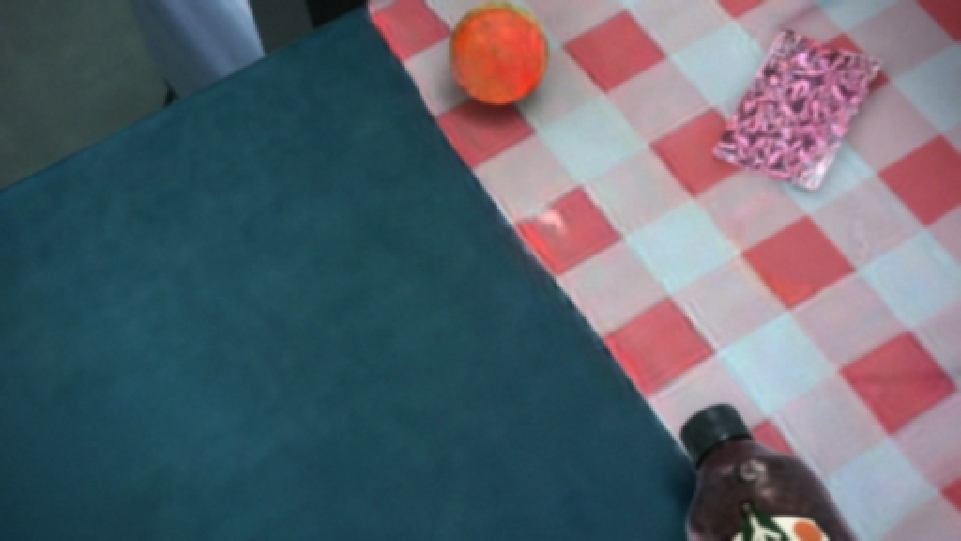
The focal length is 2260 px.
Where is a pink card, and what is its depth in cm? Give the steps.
Location: (777, 136)
Endpoints: (751, 82), (846, 133)
Apparent size = √((846 − 751)² + (133 − 82)²) = 108 px
Physical size ≈ 5.7 cm
Distance from the camera = focal length × physical size ÷ apparent size = 2260 × 5.7 ÷ 108 = 119.3 cm
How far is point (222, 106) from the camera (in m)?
1.196
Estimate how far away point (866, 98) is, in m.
1.149
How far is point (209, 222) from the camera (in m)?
1.155
